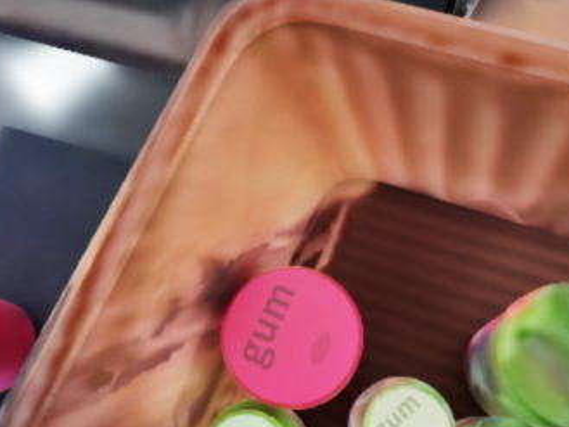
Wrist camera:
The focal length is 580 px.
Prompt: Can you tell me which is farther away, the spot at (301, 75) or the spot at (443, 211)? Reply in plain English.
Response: That's the spot at (443, 211).

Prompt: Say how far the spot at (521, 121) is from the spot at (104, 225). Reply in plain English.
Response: About 17.0cm.

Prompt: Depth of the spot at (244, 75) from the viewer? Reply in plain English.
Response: It's 23.1cm away.

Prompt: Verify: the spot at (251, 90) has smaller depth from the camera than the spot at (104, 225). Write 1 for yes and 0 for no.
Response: 0

